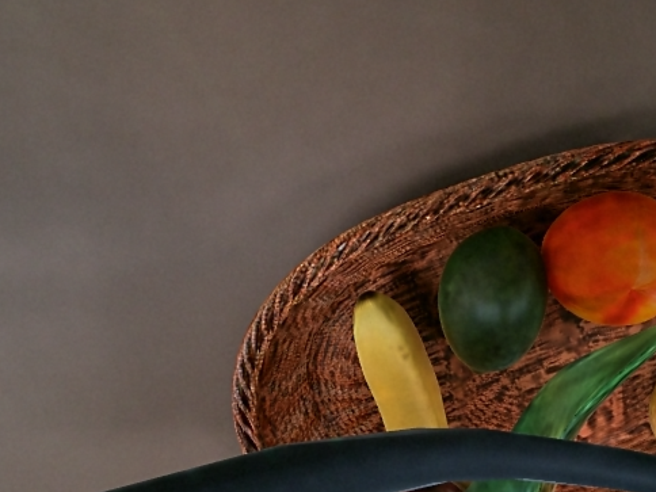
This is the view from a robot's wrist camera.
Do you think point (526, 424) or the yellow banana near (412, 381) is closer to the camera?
Point (526, 424)
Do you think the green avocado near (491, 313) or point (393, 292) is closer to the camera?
The green avocado near (491, 313)
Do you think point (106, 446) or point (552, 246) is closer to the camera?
Point (552, 246)
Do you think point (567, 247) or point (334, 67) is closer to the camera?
Point (567, 247)
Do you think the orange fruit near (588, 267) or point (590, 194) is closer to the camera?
The orange fruit near (588, 267)
